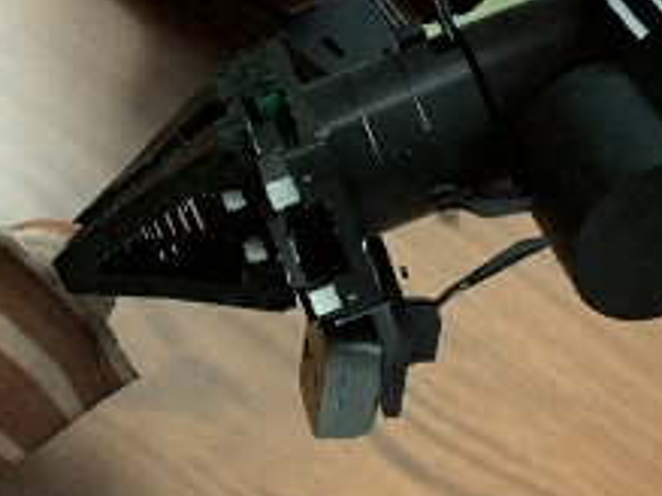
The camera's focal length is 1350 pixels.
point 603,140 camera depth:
15.3 inches
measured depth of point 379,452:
28.7 inches
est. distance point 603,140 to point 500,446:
17.1 inches
